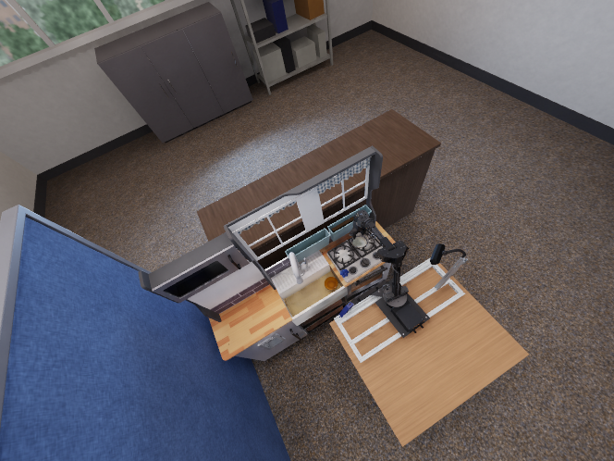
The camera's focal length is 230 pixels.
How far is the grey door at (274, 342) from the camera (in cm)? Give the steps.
Real span ≈ 33.5 cm
Edges: (249, 358), (299, 327)
Span in the image = √((299 − 249)² + (358 − 327)²) = 59 px
Depth = focal length × real span / span in the image = 230 × 33.5 / 59 = 130.6 cm
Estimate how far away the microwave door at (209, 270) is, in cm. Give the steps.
Real span ≈ 32.6 cm
Edges: (164, 296), (242, 253)
Span in the image = √((242 − 164)² + (296 − 253)²) = 89 px
Depth = focal length × real span / span in the image = 230 × 32.6 / 89 = 84.2 cm
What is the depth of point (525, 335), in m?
1.478
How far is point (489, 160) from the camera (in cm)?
214.7
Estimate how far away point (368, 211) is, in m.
1.266
